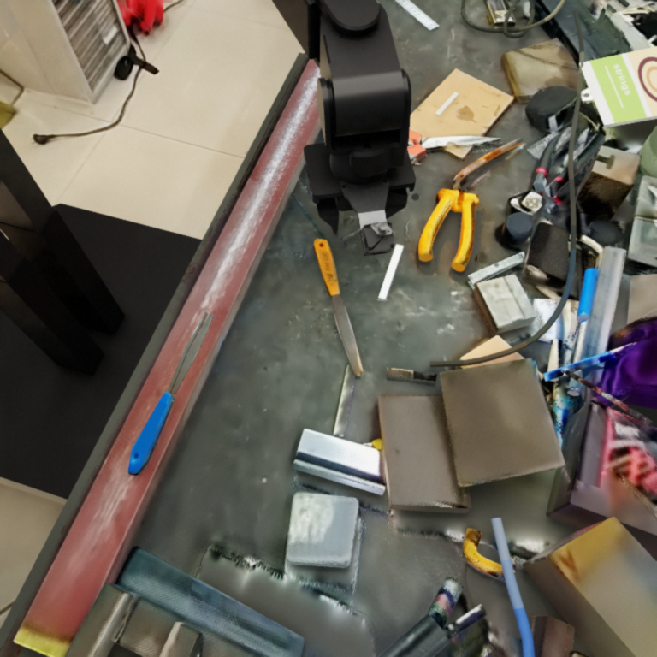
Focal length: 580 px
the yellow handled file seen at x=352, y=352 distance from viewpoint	0.642 metres
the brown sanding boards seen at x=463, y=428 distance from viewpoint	0.565 metres
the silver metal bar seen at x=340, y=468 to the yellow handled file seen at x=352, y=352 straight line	0.134 metres
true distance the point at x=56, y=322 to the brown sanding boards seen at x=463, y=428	0.743 metres
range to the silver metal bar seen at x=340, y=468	0.569 metres
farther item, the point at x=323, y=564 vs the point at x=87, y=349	the point at x=87, y=349
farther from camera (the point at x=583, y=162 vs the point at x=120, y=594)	the point at x=583, y=162
